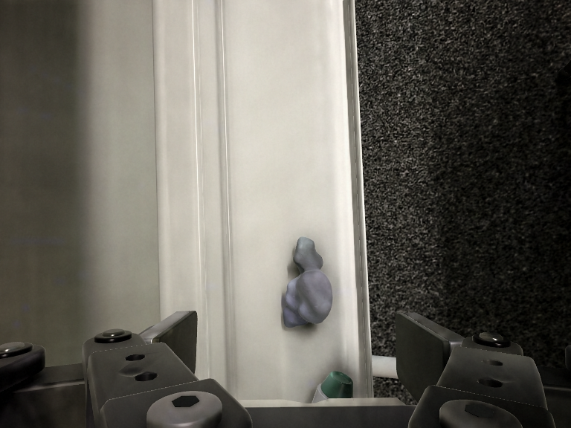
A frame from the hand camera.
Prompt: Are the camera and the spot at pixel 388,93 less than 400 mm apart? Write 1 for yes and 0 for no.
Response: 0

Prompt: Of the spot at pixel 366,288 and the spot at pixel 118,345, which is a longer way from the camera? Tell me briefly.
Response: The spot at pixel 366,288.

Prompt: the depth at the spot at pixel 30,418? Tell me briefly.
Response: Approximately 69 mm.

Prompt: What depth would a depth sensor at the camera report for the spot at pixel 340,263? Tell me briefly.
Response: Roughly 177 mm from the viewpoint.

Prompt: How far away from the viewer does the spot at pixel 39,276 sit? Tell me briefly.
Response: Roughly 411 mm.

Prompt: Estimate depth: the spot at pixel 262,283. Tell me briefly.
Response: Somewhere near 190 mm.

